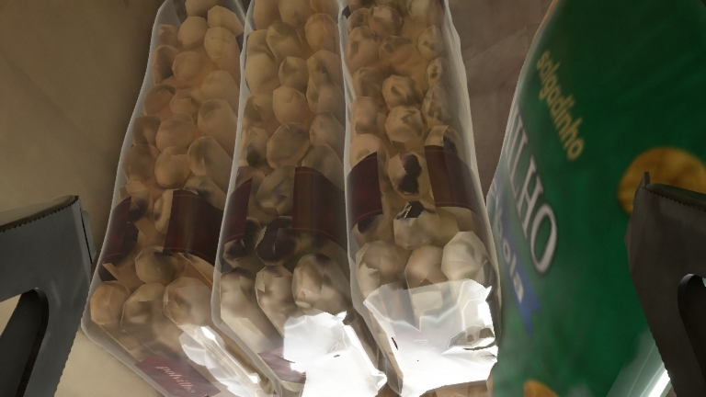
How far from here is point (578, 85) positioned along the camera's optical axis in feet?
0.699

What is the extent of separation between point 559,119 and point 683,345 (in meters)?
0.130

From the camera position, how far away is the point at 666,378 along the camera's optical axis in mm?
209

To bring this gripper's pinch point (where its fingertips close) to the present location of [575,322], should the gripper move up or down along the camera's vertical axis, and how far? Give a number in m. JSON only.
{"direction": "down", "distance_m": 0.035}

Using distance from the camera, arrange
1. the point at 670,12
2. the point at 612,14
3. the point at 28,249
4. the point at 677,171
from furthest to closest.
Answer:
the point at 612,14 → the point at 670,12 → the point at 677,171 → the point at 28,249

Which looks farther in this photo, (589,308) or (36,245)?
(589,308)

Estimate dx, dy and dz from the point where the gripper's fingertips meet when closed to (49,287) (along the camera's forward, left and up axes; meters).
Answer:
(-0.017, 0.046, -0.009)

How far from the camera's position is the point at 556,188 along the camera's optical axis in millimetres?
211

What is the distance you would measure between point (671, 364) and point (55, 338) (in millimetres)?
93

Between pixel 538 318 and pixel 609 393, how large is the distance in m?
0.033

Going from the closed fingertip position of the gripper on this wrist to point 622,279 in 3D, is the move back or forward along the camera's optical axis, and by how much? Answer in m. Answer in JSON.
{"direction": "forward", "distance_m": 0.073}

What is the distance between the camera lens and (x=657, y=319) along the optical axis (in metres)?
0.105

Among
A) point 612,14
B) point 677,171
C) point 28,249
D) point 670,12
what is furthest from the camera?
point 612,14

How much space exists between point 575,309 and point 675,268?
0.115 metres

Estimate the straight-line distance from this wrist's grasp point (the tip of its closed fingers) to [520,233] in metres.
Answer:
0.141

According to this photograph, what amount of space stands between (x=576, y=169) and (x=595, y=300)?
0.130ft

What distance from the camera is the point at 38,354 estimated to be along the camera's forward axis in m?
0.095

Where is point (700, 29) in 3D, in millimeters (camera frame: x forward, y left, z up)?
(177, -93, 45)

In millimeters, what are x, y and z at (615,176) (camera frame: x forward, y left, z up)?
(187, -74, 6)

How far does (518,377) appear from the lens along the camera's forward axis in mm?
258

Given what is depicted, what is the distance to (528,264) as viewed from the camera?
0.235 meters

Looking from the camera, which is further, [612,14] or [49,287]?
[612,14]

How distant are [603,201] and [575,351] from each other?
0.183 feet

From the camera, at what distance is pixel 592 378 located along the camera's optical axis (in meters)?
0.215

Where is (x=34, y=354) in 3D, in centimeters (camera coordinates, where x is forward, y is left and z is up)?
(9.5, 4.5, -2.2)

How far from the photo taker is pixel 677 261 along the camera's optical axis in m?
0.098

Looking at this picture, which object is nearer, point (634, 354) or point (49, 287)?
point (49, 287)
